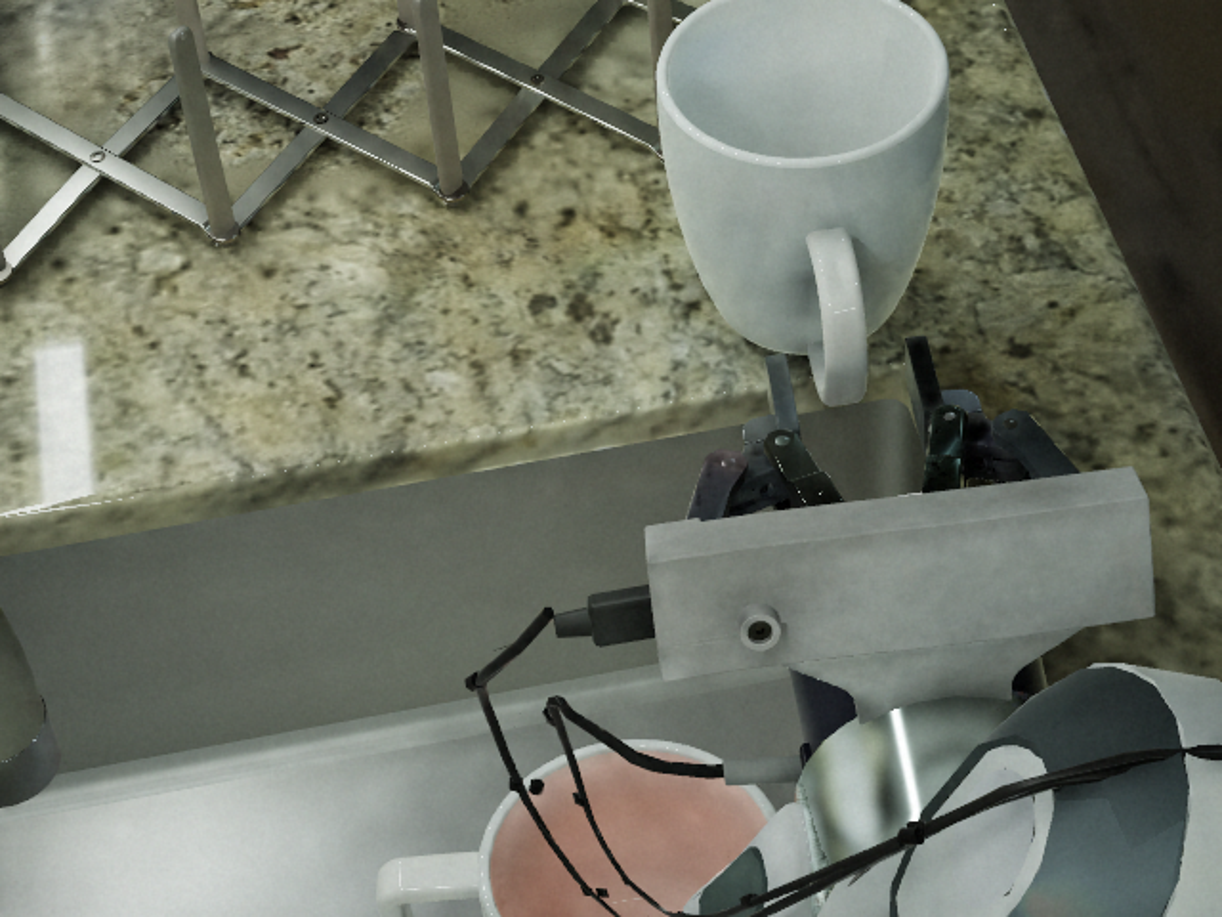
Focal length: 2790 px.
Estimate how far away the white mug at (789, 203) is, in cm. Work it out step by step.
Physical size ≈ 8.6 cm
Edges: (674, 203), (935, 203)
Size in pixels = 935 - 674 = 261 px
Distance from the camera = focal length · physical size / size in pixels = 2790 · 8.6 / 261 = 91.9 cm
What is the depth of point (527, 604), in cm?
102.9
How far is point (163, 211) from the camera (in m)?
1.05
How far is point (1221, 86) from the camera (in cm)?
240.4
